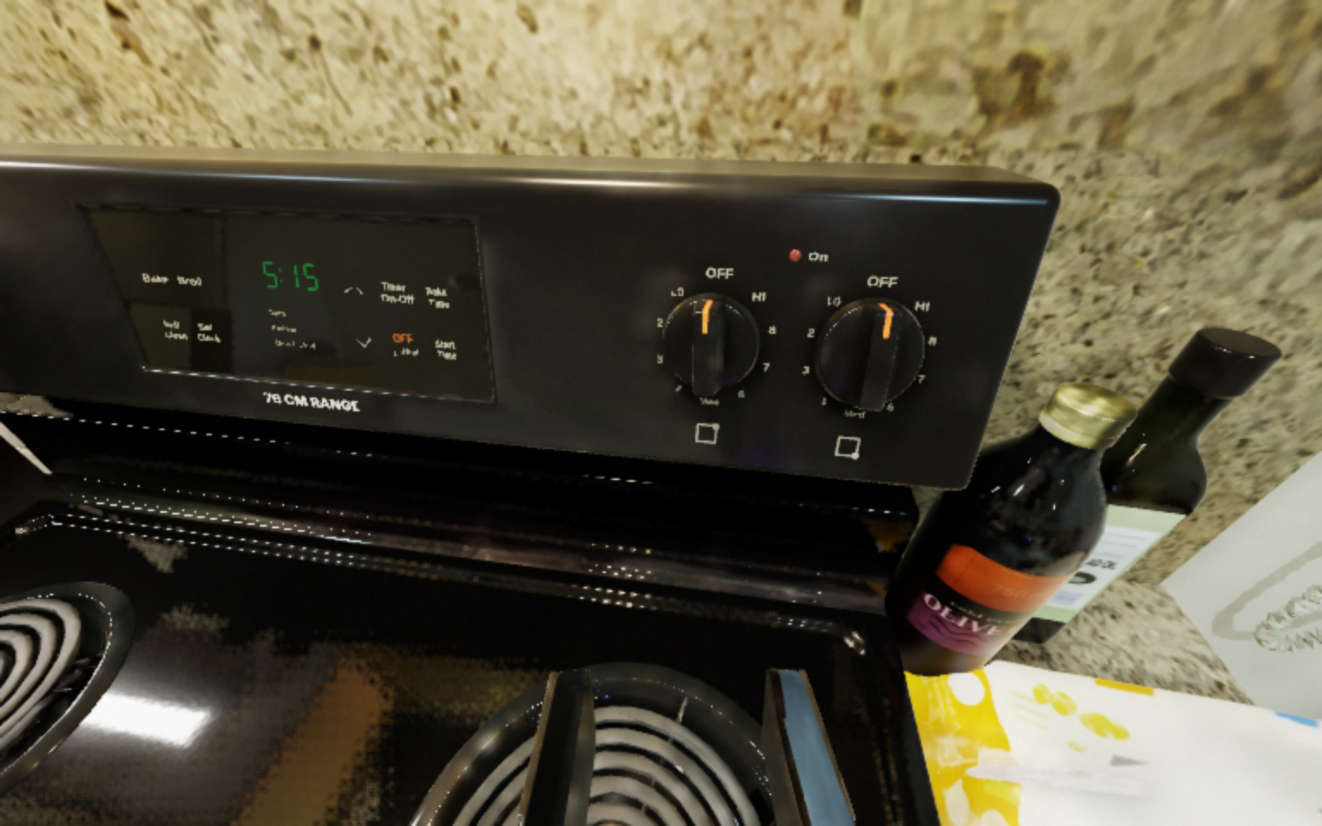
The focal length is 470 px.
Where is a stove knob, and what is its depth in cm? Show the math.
Pixel: (706, 355)
Endpoints: (678, 306), (743, 376)
Span in the image = sqrt((743 - 678)^2 + (376 - 306)^2) = 96 px
True span: about 4.6 cm
Depth = focal length * true span / span in the image = 470 * 4.6 / 96 = 22.5 cm
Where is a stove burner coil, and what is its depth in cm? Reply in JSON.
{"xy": [618, 816], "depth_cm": 25.1}
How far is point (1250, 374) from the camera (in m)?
0.232
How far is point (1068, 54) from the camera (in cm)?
21.7
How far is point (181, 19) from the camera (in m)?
0.263
